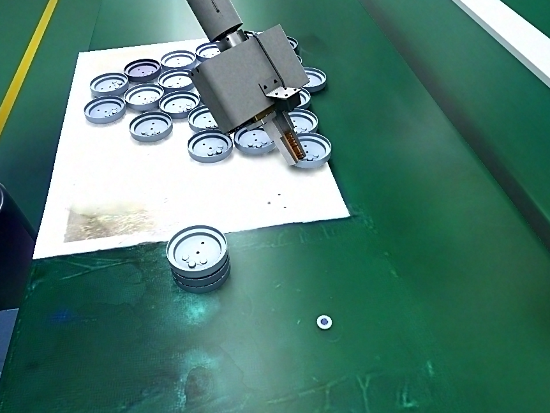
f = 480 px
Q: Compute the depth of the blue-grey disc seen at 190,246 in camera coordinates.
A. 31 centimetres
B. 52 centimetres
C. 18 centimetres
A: B
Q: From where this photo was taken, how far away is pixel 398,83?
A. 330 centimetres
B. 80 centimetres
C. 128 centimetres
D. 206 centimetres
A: B
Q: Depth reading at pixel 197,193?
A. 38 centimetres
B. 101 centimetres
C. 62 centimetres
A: C
